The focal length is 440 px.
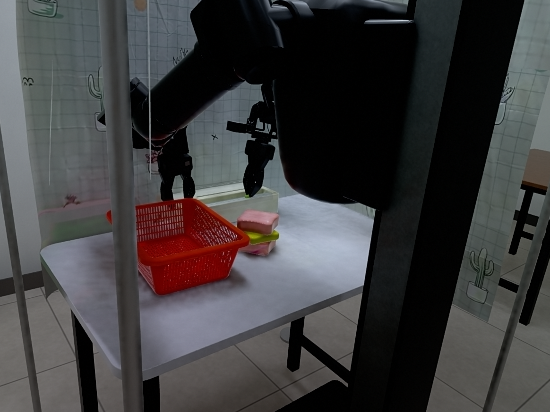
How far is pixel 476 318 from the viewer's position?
232.3 cm

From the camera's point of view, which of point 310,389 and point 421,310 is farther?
point 310,389

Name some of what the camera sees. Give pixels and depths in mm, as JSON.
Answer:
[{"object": "red basket", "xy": [152, 272], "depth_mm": 915}, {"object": "pink block", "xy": [250, 223], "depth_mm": 1147}]

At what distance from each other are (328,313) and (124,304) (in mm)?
1936

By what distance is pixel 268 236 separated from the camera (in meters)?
1.158

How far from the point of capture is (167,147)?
1173 millimetres

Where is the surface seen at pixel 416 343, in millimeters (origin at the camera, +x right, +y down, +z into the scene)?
(242, 236, 755)

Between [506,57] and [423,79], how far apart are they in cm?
14.1

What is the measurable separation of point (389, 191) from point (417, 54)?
20.2 cm

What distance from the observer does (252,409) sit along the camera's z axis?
1.630 meters

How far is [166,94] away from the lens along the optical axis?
71.2cm

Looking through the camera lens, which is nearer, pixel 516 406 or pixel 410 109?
pixel 410 109

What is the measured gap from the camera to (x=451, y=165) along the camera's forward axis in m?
0.644

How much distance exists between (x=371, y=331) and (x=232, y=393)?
1.117 metres

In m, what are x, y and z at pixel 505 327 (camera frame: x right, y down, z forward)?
(1.181, 0.623, 2.266)

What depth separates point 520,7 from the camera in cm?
62.7

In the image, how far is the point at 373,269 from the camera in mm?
740

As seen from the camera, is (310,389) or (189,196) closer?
(189,196)
